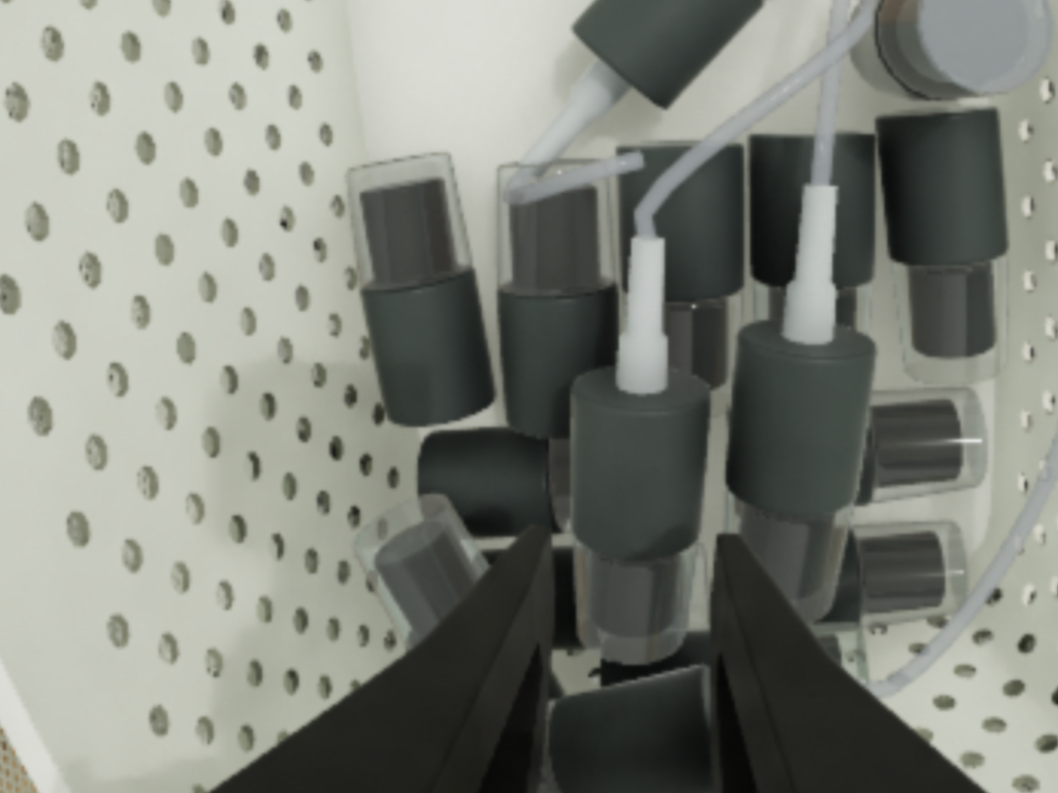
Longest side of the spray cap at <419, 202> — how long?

1.7 in

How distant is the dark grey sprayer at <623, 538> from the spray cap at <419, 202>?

2.3 in

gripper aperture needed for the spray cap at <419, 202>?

0.8 in

